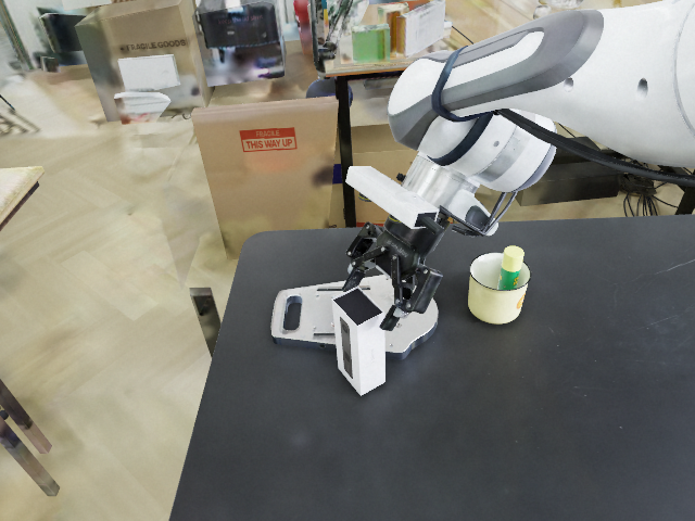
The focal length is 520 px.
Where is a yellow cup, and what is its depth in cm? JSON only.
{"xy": [493, 310], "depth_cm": 83.8}
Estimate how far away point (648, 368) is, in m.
0.771
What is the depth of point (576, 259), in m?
0.967
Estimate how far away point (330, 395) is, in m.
0.786
